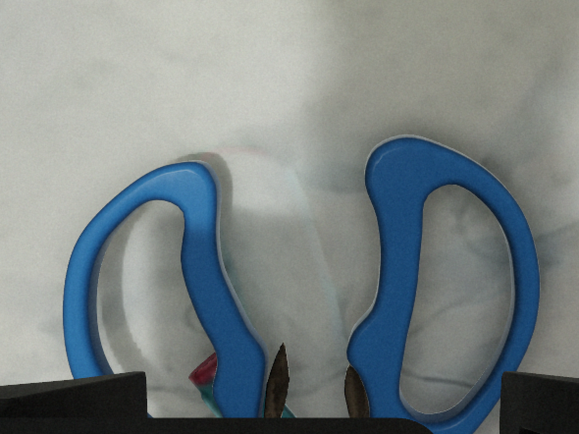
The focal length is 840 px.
the blue handled scissors at (394, 175) depth: 21 cm
Image up/down needed from the gripper's centerline for the blue handled scissors at (394, 175): up
distance, fingertips to the point at (176, 257): 8 cm
